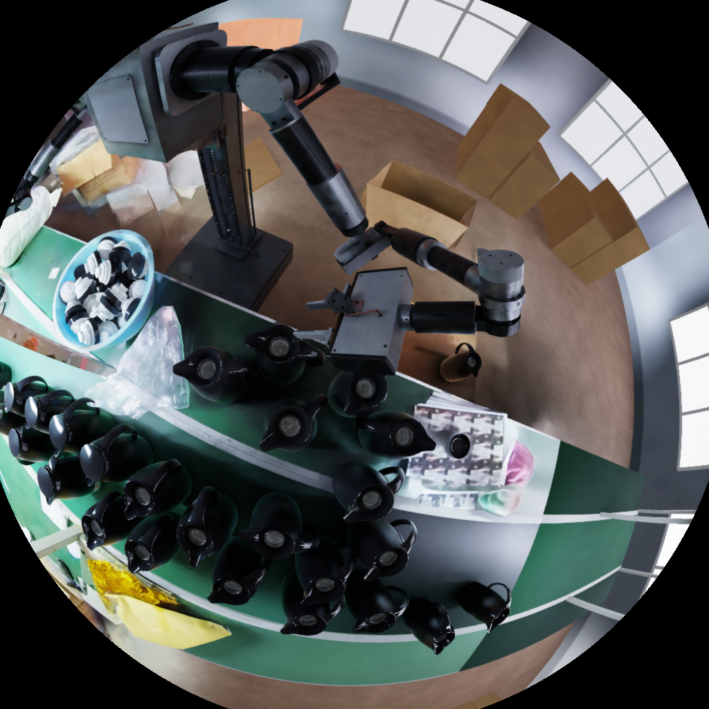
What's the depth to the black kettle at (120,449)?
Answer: 379 mm
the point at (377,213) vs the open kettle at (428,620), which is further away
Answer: the point at (377,213)
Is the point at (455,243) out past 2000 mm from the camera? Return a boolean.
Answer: false
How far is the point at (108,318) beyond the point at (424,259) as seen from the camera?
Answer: 88 mm
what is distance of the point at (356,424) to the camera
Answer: 532 mm
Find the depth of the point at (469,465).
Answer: 673 mm
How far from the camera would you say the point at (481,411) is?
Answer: 747 mm
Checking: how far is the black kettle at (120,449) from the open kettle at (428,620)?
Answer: 913 mm
